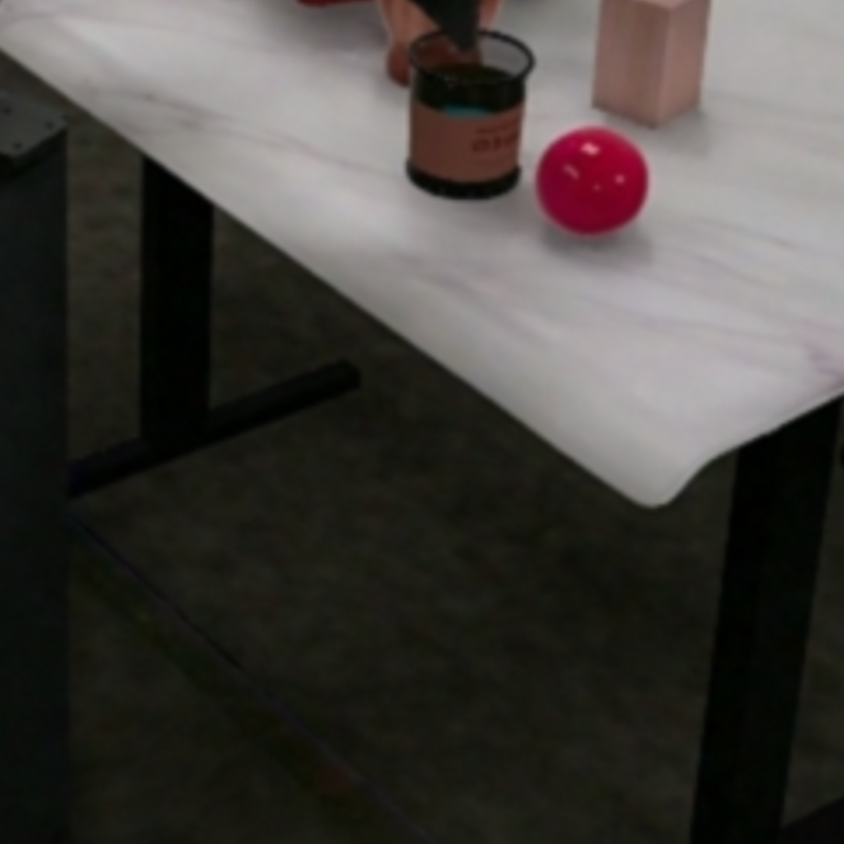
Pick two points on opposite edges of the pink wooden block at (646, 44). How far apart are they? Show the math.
Real size ≈ 8.2 cm
Edge pixels: (595, 39), (703, 51)
Size in the image = √((703 − 595)² + (51 − 39)²) = 109 px
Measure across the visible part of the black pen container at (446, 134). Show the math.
Real size ≈ 8.1 cm
Edge pixels: (410, 113), (524, 113)
Size in the image = 524 − 410 = 114 px
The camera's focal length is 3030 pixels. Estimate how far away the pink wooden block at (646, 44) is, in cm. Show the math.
Distance from the camera = focal length × real size / size in the image = 3030 × 8.2 / 109 = 227.9 cm
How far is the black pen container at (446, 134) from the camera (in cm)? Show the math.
Distance from the camera = focal length × real size / size in the image = 3030 × 8.1 / 114 = 215.3 cm
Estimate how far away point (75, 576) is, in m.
3.009
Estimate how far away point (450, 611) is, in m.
2.953
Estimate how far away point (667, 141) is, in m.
2.277
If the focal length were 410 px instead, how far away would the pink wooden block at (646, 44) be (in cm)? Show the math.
Distance from the camera = focal length × real size / size in the image = 410 × 8.2 / 109 = 30.8 cm
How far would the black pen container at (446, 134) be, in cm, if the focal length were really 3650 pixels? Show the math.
Distance from the camera = focal length × real size / size in the image = 3650 × 8.1 / 114 = 259.3 cm
